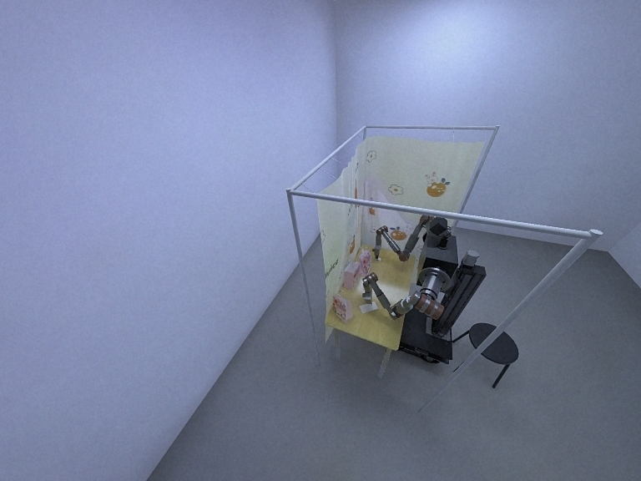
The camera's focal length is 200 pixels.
**Question:** Depth reading at the pink paper bag at (339, 307)?
1) 0.71 metres
2) 1.54 metres
3) 0.33 metres
**Answer:** 2

**Question:** Between the spot at (453, 239) and the spot at (579, 407), what's closest to the camera?
1) the spot at (453, 239)
2) the spot at (579, 407)
**Answer:** 1

**Question:** Checking: how far is the stool at (504, 351) from my camera right now?
1) 5.77 metres
2) 3.04 metres
3) 0.85 metres
4) 1.61 metres
**Answer:** 4

**Question:** Quick sanity check: the spot at (342, 412) more than 2.8 metres out from the camera?
1) No
2) Yes
**Answer:** 1

**Question:** the spot at (442, 335) further than 4 metres from cam
1) Yes
2) No
**Answer:** 2

**Question:** How far do you reckon the spot at (453, 239) is from the pink paper bag at (339, 307)?
1) 0.48 metres
2) 1.82 metres
3) 3.56 metres
4) 0.93 metres
**Answer:** 4

**Question:** What depth does the camera see the spot at (598, 432) at?
1) 1.54 metres
2) 0.86 metres
3) 0.27 metres
4) 0.48 metres
**Answer:** 1

**Question:** What's the distance from my viewpoint to the spot at (602, 453)?
1) 0.88 metres
2) 0.53 metres
3) 0.32 metres
4) 1.46 metres
**Answer:** 4

